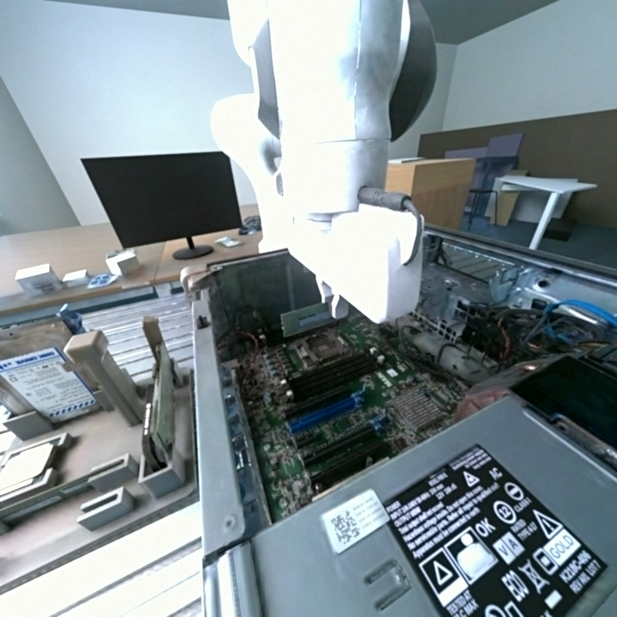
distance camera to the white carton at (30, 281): 86.8 cm
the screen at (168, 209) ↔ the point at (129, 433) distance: 101.1 cm
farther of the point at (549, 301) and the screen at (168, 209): the screen at (168, 209)
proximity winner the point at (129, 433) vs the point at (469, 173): the point at (129, 433)
